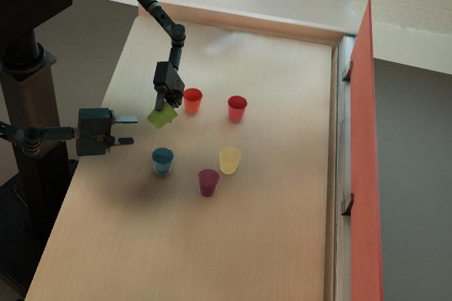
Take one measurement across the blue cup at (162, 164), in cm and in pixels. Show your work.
Real size ≈ 9.8 cm
Edges: (162, 147), (162, 175)
Size in the image = 175 − 147 = 28 px
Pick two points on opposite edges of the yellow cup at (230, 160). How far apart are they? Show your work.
Real size ≈ 10.0 cm
Edges: (230, 146), (230, 173)
Size in the image = 173 − 146 = 27 px
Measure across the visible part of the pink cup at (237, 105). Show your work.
Real size ≈ 10.2 cm
Edges: (237, 95), (237, 121)
Size in the image = 121 − 95 = 26 px
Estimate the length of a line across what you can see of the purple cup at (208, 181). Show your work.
Real size ≈ 9.9 cm
Edges: (208, 168), (208, 197)
Size in the image = 197 − 168 = 29 px
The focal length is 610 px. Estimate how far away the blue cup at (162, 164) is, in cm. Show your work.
Distance = focal length × real size ÷ size in the image = 610 × 9.8 ÷ 28 = 213.5 cm
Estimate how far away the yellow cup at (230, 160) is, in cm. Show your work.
Distance = focal length × real size ÷ size in the image = 610 × 10.0 ÷ 27 = 225.9 cm
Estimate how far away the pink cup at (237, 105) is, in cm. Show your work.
Distance = focal length × real size ÷ size in the image = 610 × 10.2 ÷ 26 = 239.3 cm
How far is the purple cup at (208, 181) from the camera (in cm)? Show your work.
Distance = focal length × real size ÷ size in the image = 610 × 9.9 ÷ 29 = 208.2 cm
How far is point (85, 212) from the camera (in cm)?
207.3
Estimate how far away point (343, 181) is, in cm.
221.8
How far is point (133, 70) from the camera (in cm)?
256.6
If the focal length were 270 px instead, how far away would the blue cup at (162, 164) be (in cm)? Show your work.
Distance = focal length × real size ÷ size in the image = 270 × 9.8 ÷ 28 = 94.5 cm
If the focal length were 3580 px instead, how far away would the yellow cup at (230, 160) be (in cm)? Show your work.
Distance = focal length × real size ÷ size in the image = 3580 × 10.0 ÷ 27 = 1325.9 cm
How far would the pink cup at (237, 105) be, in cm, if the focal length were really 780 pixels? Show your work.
Distance = focal length × real size ÷ size in the image = 780 × 10.2 ÷ 26 = 306.0 cm
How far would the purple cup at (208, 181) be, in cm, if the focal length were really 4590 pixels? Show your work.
Distance = focal length × real size ÷ size in the image = 4590 × 9.9 ÷ 29 = 1566.9 cm
